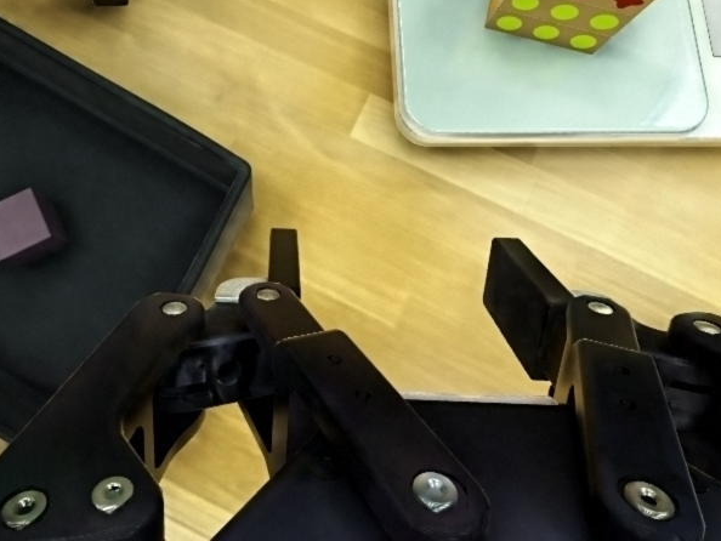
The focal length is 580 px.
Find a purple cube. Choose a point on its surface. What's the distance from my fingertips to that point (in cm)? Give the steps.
Where the fingertips would meet: at (389, 257), depth ≈ 17.0 cm
Purple cube: at (22, 241), depth ≈ 25.3 cm
Ahead = object depth − fingertip depth = 25.3 − 17.0 = 8.3 cm
Right of the fingertips ≈ -14.6 cm
Down from the fingertips ≈ 0.3 cm
Total distance = √(ahead² + right² + down²) = √(8.3² + (-14.6)² + 0.3²) = 16.8 cm
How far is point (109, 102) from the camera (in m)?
0.251
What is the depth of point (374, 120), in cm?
30.8
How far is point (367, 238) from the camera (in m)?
0.293
